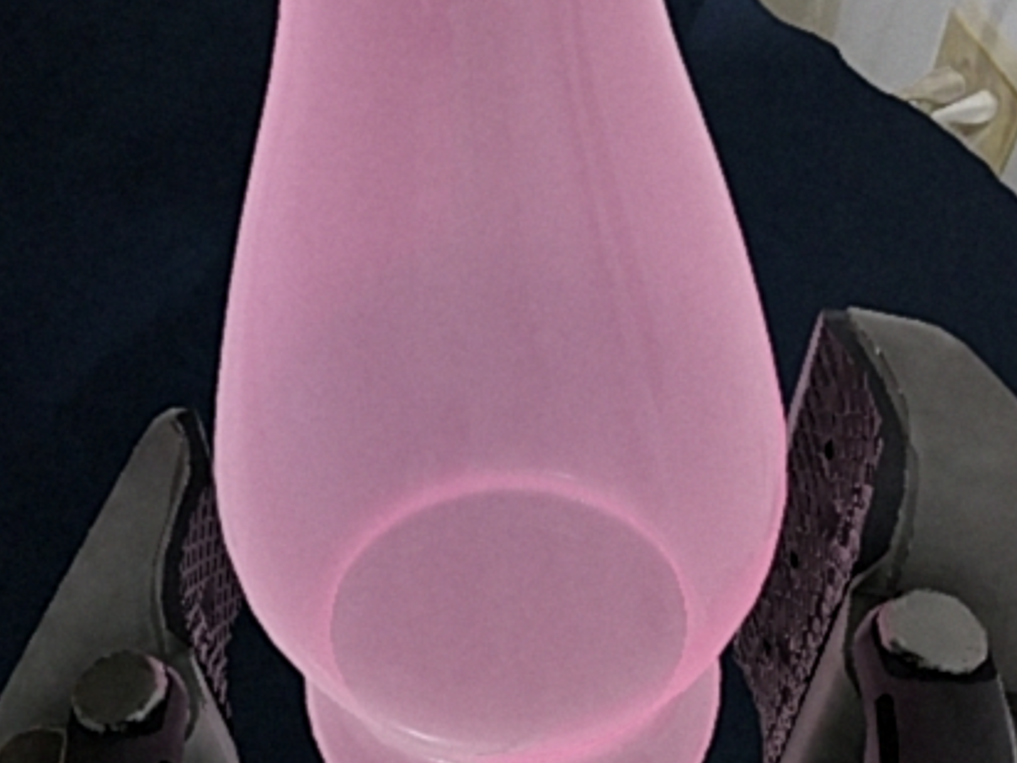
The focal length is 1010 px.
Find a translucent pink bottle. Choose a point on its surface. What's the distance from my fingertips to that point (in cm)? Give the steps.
Where the fingertips would meet: at (492, 397), depth ≈ 13.3 cm
Translucent pink bottle: at (503, 72), depth ≈ 6.3 cm
Forward = object depth − fingertip depth = 6.3 − 13.3 = -7.0 cm
Right of the fingertips ≈ -0.3 cm
Down from the fingertips ≈ -1.4 cm
Total distance = √(forward² + right² + down²) = √((-7.0)² + (-0.3)² + (-1.4)²) = 7.1 cm
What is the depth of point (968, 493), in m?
0.08
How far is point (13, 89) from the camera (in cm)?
33.3
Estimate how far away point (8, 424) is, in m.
0.25
